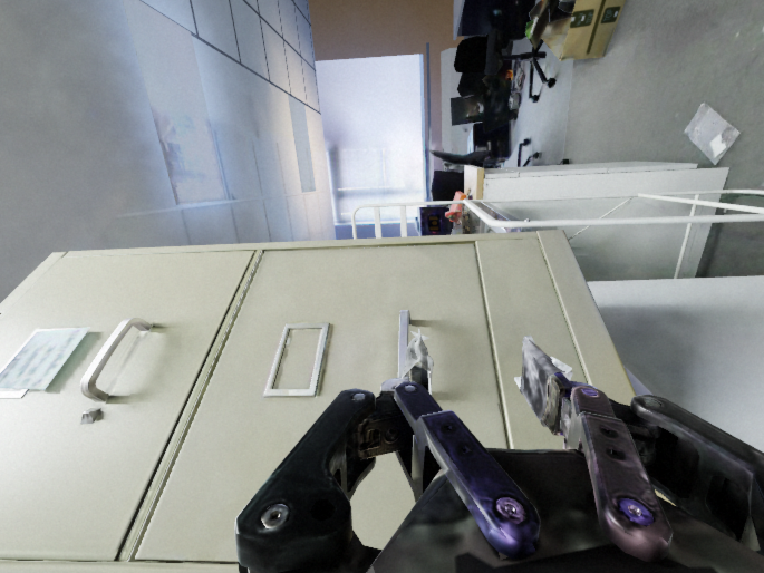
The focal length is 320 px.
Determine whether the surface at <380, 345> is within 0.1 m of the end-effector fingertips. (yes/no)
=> no
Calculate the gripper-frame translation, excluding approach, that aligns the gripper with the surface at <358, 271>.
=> left 0.100 m; up 0.000 m
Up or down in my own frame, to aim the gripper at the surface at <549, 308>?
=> down
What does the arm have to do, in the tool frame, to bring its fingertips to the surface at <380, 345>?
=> left 0.064 m; down 0.067 m; forward 0.175 m
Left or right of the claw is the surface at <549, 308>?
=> right
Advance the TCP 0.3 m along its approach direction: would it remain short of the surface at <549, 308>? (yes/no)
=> no
